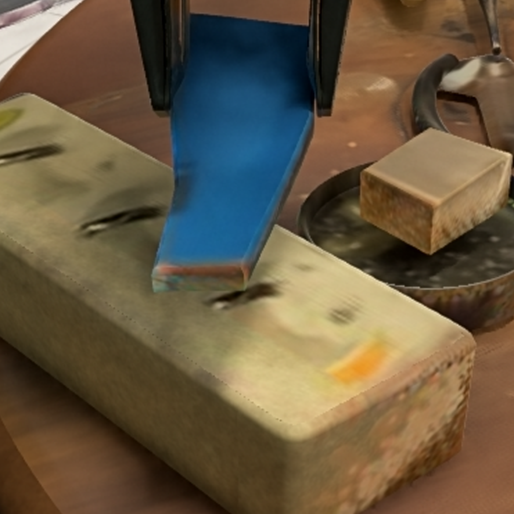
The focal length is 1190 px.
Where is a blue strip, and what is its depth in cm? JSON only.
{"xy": [219, 157], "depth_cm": 25.2}
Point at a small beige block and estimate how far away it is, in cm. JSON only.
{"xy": [450, 190], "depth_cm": 30.0}
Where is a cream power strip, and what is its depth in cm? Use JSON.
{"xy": [288, 391], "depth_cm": 24.0}
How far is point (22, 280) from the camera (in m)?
0.292
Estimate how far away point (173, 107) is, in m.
0.268
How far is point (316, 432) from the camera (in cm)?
23.3
